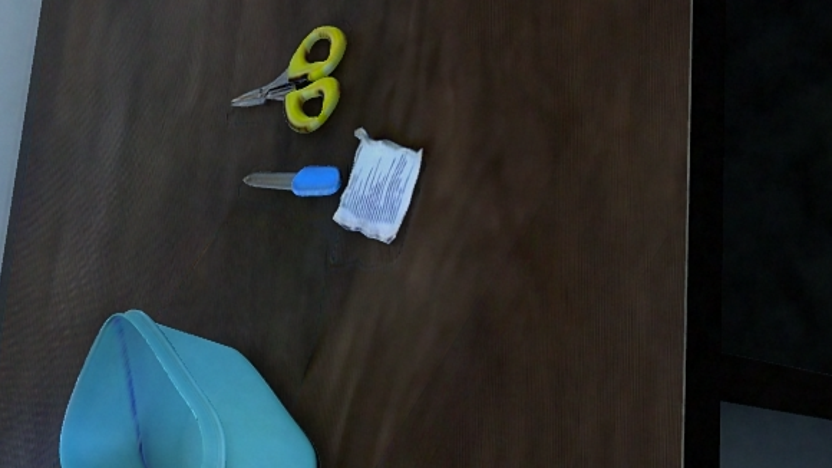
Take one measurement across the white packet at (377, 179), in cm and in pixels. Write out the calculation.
Actual size ≈ 4.2 cm
Edge pixels: (362, 232), (389, 140)
Size in pixels = sqrt((389 - 362)^2 + (232 - 140)^2) = 96 px
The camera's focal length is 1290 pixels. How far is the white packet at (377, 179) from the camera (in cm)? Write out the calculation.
Depth = focal length * actual size / size in pixels = 1290 * 4.2 / 96 = 56.4 cm
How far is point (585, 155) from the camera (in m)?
0.478
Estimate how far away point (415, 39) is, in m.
0.580
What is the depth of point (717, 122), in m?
0.453
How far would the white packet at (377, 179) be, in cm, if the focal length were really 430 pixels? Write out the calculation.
Depth = focal length * actual size / size in pixels = 430 * 4.2 / 96 = 18.8 cm
